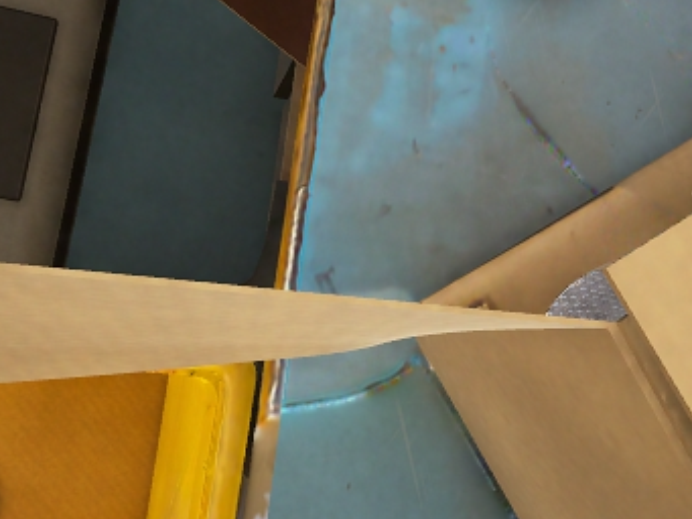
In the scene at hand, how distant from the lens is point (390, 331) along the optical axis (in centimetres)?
33.0

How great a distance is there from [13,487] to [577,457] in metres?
0.571

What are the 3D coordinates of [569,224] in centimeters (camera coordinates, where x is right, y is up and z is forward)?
(10.2, 1.6, 43.4)

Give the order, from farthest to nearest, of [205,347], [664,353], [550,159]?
[550,159] → [205,347] → [664,353]

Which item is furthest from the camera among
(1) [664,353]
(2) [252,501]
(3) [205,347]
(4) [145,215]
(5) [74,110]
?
(4) [145,215]

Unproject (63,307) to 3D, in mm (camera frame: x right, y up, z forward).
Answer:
(-84, -14, 280)

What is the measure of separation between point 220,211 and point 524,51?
0.805m

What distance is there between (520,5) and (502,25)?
0.014 meters

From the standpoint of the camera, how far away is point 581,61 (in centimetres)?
45.7

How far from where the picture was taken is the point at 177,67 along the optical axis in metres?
1.221

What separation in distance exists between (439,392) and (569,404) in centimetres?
12.2

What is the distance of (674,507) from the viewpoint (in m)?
0.282

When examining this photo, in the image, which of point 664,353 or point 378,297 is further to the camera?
point 378,297

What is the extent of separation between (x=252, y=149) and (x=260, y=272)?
20.60 inches

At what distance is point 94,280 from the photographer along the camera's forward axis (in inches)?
9.40

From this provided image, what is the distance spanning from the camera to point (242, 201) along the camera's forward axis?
1.224 metres

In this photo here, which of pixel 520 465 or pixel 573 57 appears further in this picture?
pixel 573 57

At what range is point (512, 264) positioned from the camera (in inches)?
16.79

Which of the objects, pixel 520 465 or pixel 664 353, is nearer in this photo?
pixel 664 353

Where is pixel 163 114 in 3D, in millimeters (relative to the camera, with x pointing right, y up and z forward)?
(-234, 186, 1212)

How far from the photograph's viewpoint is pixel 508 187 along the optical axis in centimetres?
44.4

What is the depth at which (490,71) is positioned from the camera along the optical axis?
1.467 ft
